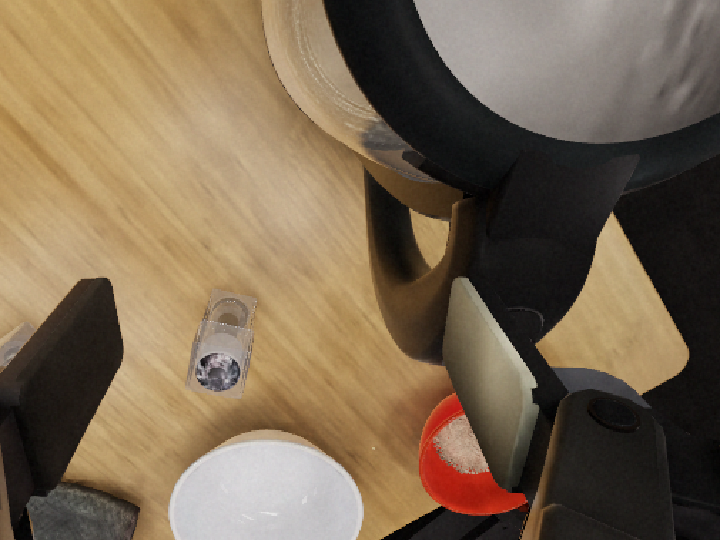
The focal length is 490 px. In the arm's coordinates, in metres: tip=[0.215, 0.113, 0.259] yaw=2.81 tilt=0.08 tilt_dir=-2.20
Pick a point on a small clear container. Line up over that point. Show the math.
Small clear container: pixel (234, 328)
Spot straight below the gripper: (285, 148)
Error right in the image ~ -0.035 m
Error up in the image ~ -0.110 m
Image right, in the arm's axes = (cos(yaw), sin(yaw)) = (cos(2.81), sin(2.81)) = (-0.946, 0.326)
Image up, in the arm's axes = (-sin(yaw), cos(yaw)) = (-0.326, -0.946)
Move = error right * image right + error up * image up = -0.035 * (-0.946, 0.326) + (-0.110) * (-0.326, -0.946) = (0.069, 0.093) m
Target = tip + move = (0.215, 0.113) + (0.069, 0.093) = (0.284, 0.206) m
Length of the move = sqrt(0.069**2 + 0.093**2) = 0.116 m
Already lined up (within 0.02 m)? 0.116 >= 0.02, so no
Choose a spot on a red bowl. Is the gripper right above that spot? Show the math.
Red bowl: pixel (474, 497)
Spot straight below the gripper: (285, 148)
Error right in the image ~ 0.153 m
Error up in the image ~ -0.279 m
Image right, in the arm's axes = (cos(yaw), sin(yaw)) = (cos(2.81), sin(2.81)) = (-0.946, 0.326)
Image up, in the arm's axes = (-sin(yaw), cos(yaw)) = (-0.326, -0.946)
Move = error right * image right + error up * image up = 0.153 * (-0.946, 0.326) + (-0.279) * (-0.326, -0.946) = (-0.054, 0.314) m
Target = tip + move = (0.215, 0.113) + (-0.054, 0.314) = (0.161, 0.427) m
Length of the move = sqrt((-0.054)**2 + 0.314**2) = 0.319 m
Lined up (within 0.02 m)? 0.319 >= 0.02, so no
